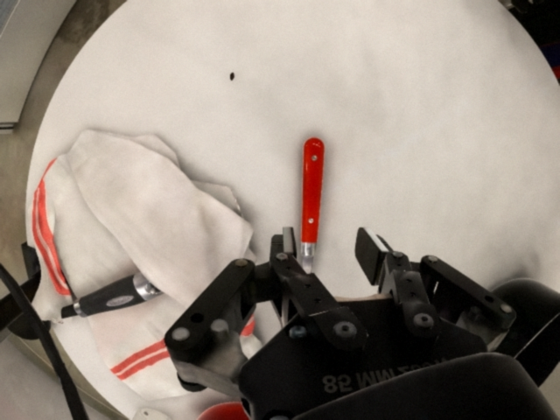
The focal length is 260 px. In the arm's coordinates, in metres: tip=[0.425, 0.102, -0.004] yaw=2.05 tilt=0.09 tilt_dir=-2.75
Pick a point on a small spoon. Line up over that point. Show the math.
Small spoon: at (311, 169)
Going straight down, the gripper lands at: (314, 219)
Offset right in the picture: about -0.005 m
Offset up in the picture: about 0.041 m
Picture right, in the arm's axes = (cos(yaw), sin(yaw)) = (cos(2.05), sin(2.05)) = (-0.461, 0.887)
Picture up, in the arm's axes = (-sin(yaw), cos(yaw)) = (-0.887, -0.461)
Move = offset right * picture right + offset up * picture up = -0.005 * (-0.461, 0.887) + 0.041 * (-0.887, -0.461) = (-0.034, -0.023) m
New position = tip + move = (0.425, 0.102) + (-0.034, -0.023) = (0.391, 0.079) m
Distance to move = sqrt((-0.034)^2 + (-0.023)^2) = 0.041 m
Lined up already (within 0.02 m)? 0.041 >= 0.02, so no
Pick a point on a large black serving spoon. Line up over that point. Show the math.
Large black serving spoon: at (117, 290)
Going straight down, the gripper lands at: (314, 219)
Offset right in the picture: about -0.183 m
Offset up in the picture: about -0.068 m
Picture right, in the arm's axes = (cos(yaw), sin(yaw)) = (cos(2.05), sin(2.05)) = (-0.461, 0.887)
Picture up, in the arm's axes = (-sin(yaw), cos(yaw)) = (-0.887, -0.461)
Move = offset right * picture right + offset up * picture up = -0.183 * (-0.461, 0.887) + (-0.068) * (-0.887, -0.461) = (0.145, -0.131) m
New position = tip + move = (0.425, 0.102) + (0.145, -0.131) = (0.570, -0.029) m
Distance to move = sqrt(0.145^2 + (-0.131)^2) = 0.195 m
Lined up already (within 0.02 m)? 0.195 >= 0.02, so no
